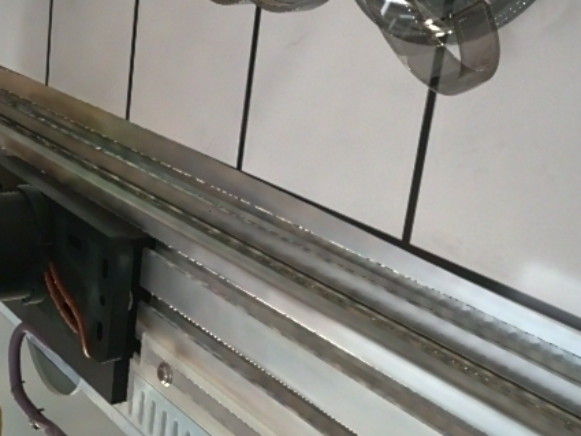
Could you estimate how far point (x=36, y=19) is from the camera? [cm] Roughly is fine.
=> 51
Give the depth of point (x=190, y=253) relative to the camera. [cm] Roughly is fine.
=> 40
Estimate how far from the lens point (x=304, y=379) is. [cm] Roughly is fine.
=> 35
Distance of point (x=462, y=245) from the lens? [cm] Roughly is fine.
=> 28
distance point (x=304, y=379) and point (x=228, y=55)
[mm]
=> 144
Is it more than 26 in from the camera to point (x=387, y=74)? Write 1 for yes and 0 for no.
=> 0
